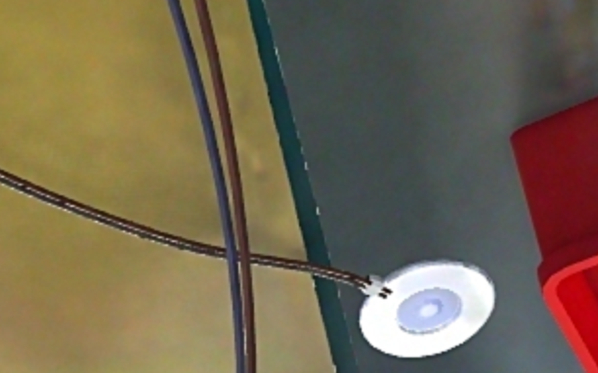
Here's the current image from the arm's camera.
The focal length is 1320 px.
**Question:** From this vantage point, how far off is the spot at pixel <567, 14> (inches)?
**Answer:** Approx. 44.0 in

**Question:** So how far away from us is the spot at pixel <520, 223> in this picture (inches)?
**Answer:** Approx. 51.6 in

**Question:** Estimate the camera's range to the spot at pixel <503, 239>. (in inches)
**Answer:** Approx. 52.2 in

**Question:** Compute the depth of the spot at pixel <532, 82> in camera coordinates. (in inches)
**Answer:** Approx. 46.1 in

**Question:** Depth reading at the spot at pixel <595, 133> (inches)?
**Answer:** Approx. 46.0 in

**Question:** At what distance from the camera does the spot at pixel <348, 71> appear (inches)?
**Answer:** Approx. 44.7 in

**Question:** In the actual world, the spot at pixel <503, 239> is how far from the spot at pixel <348, 71> (inches)?
**Answer:** Approx. 11.5 in

**Question:** Is the spot at pixel <585, 227> less than 97 in out from the lens? (yes/no)
**Answer:** Yes

